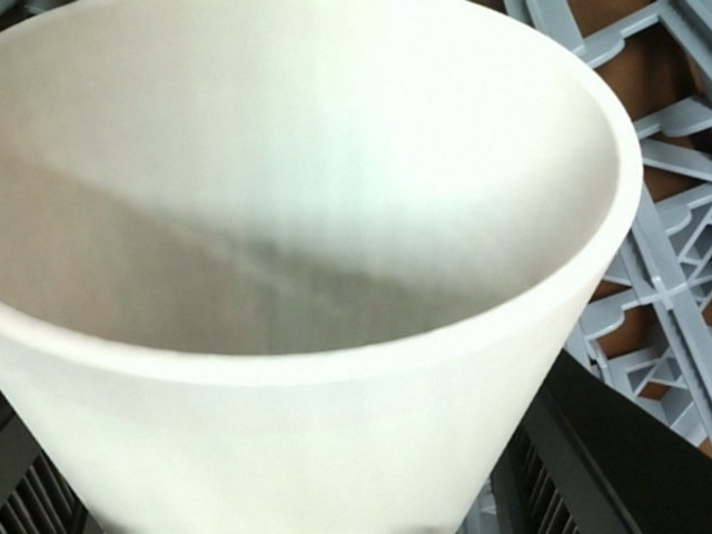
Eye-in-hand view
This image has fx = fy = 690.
**Find out if the spot at x=3, y=261 is farther than 20cm from the camera
(yes/no)**
no

**How far is the spot at x=142, y=265 from where the picture was taken in centimetres?**
About 11.4cm.

**What is the depth value of the spot at x=18, y=148 in centimetres?**
That's 8.6cm.

**Is the spot at x=671, y=215 at less than 33cm from the camera? (yes/no)**
yes

**What's the distance to the spot at x=148, y=186 from the camera position in centimetres?**
Its depth is about 10.9cm.

**Depth reading at the spot at x=683, y=497 in centimetres?**
Looks like 7.2cm.

